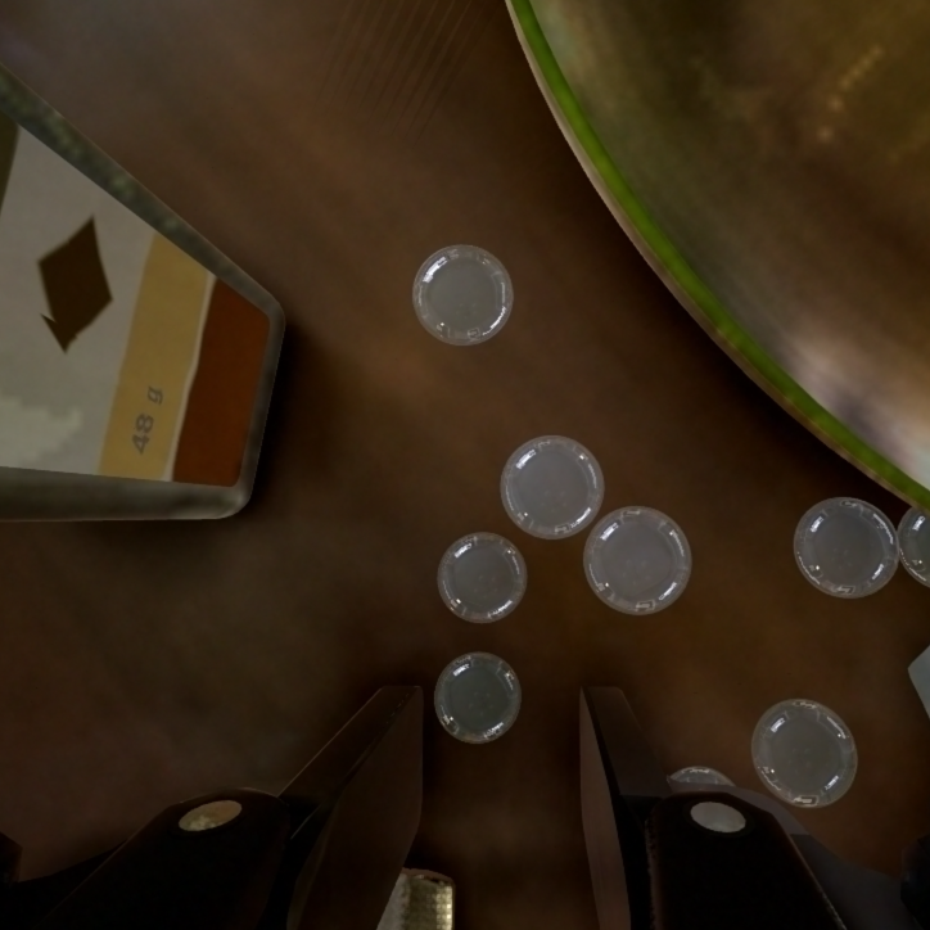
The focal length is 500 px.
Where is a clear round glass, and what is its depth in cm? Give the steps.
Position in the image: (484, 699)
Opposite edges: (445, 729), (509, 665)
Size in the image = sqrt((509 - 445)^2 + (729 - 665)^2) = 91 px
Physical size: about 1.5 cm
Distance = focal length * physical size / size in the image = 500 * 1.5 / 91 = 8.2 cm
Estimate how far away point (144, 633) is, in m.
0.092
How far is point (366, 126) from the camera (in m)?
0.101
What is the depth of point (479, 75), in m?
0.102
